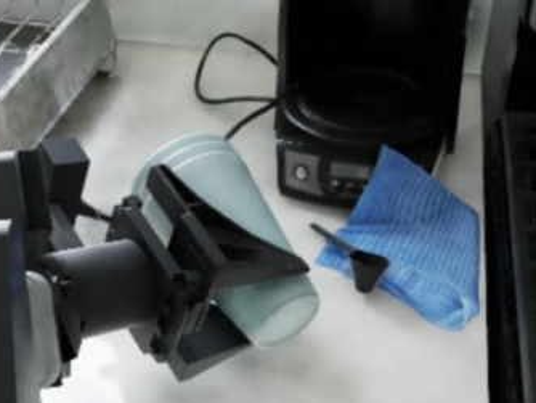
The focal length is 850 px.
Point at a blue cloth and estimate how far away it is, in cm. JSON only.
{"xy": [432, 235], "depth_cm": 76.8}
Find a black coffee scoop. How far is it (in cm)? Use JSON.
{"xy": [376, 267], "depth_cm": 67.7}
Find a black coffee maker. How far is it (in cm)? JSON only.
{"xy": [339, 106], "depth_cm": 83.7}
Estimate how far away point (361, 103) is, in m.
0.84
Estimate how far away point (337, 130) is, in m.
0.80
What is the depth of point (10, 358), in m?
0.20
